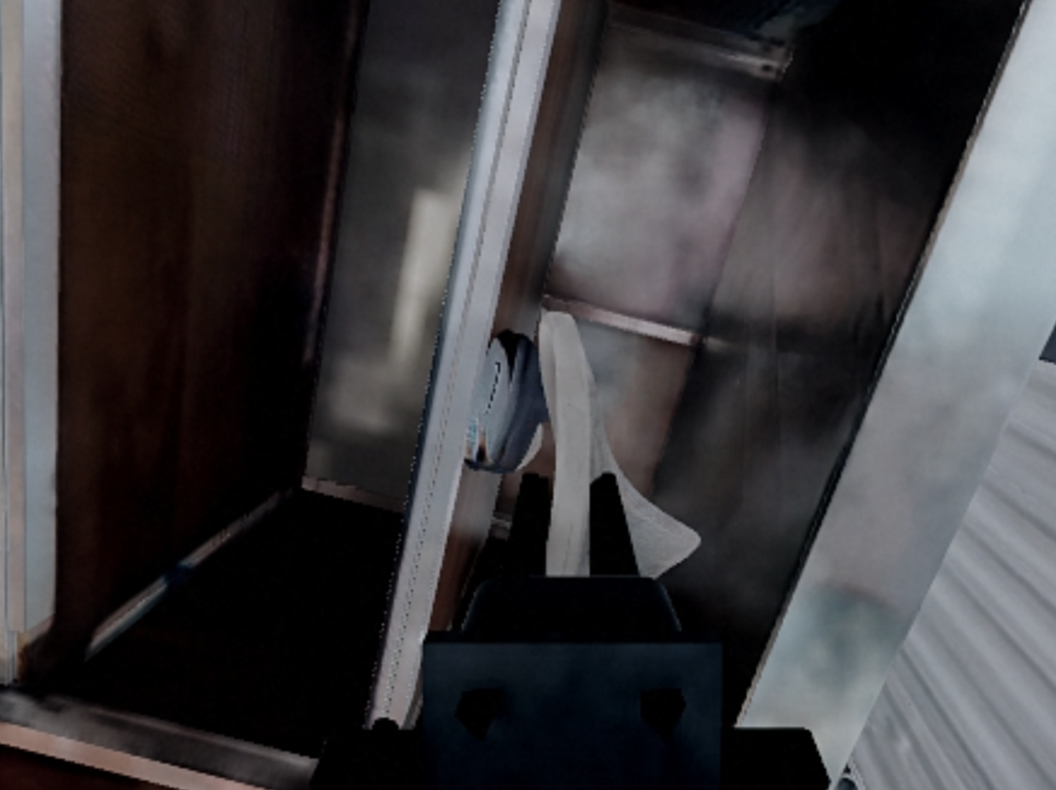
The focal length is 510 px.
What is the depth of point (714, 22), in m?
0.611
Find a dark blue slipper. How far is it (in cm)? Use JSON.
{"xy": [499, 438], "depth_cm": 34.7}
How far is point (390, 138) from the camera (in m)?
0.687
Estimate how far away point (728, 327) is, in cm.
61.0
